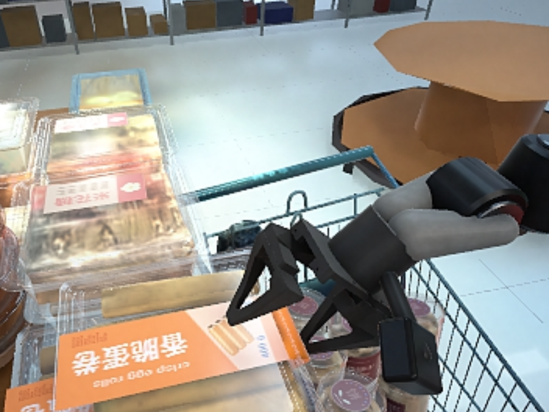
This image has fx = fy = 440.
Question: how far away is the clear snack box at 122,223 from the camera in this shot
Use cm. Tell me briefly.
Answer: I'd say 48.6 cm.

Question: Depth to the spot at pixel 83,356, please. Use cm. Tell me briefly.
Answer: Roughly 34.9 cm.

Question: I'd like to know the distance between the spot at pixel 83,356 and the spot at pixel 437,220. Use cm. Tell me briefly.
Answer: Around 30.1 cm, point to point.

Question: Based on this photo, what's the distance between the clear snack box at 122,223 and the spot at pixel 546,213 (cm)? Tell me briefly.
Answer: approx 39.3 cm

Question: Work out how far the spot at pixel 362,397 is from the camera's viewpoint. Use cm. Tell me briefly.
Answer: 77.1 cm or so.

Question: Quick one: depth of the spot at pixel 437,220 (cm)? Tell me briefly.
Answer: The camera is 33.8 cm from the spot at pixel 437,220.

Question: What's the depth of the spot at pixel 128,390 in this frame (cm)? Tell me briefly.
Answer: Somewhere near 33.0 cm.

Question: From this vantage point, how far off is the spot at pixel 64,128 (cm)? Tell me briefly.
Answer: 68.8 cm or so.

